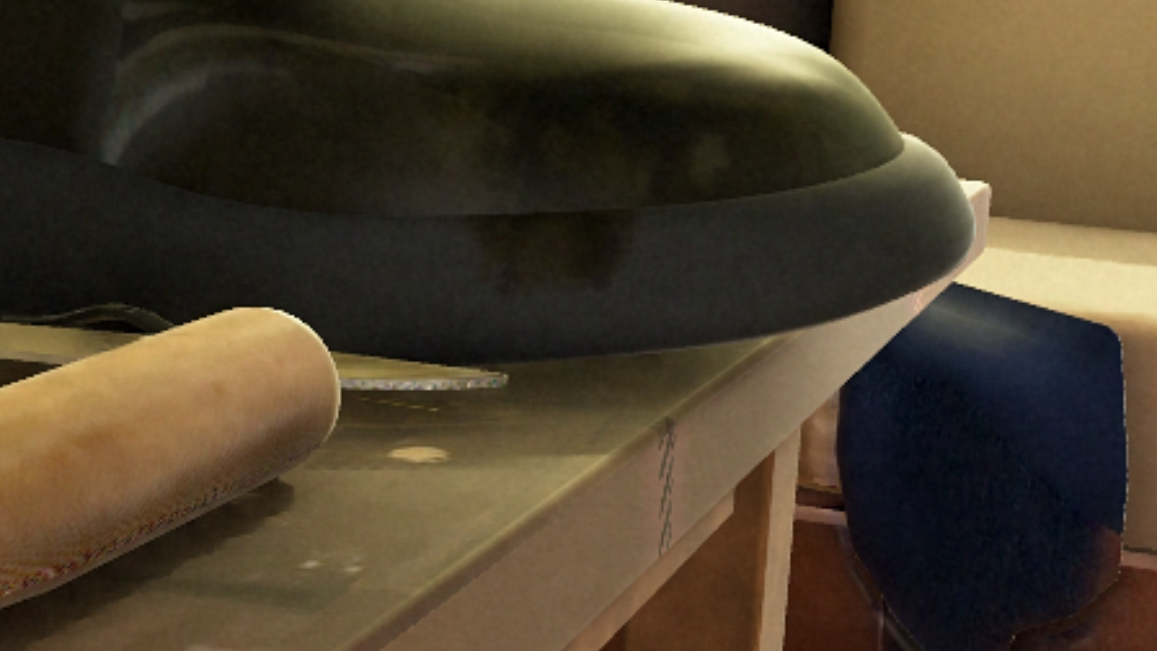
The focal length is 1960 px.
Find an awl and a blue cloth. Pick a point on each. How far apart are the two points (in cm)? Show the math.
Awl: at (73, 461), depth ≈ 18.1 cm
Blue cloth: at (1031, 471), depth ≈ 102.7 cm
Difference across the image ≈ 36.4 cm
Depth difference = 102.7 - 18.1 = 84.6 cm
Distance = sqrt(difference across the image^2 + depth difference^2) = sqrt(36.4^2 + 84.6^2) = 92.1 cm
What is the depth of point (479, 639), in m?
0.211
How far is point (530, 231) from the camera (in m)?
0.274
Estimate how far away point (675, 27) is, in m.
0.303
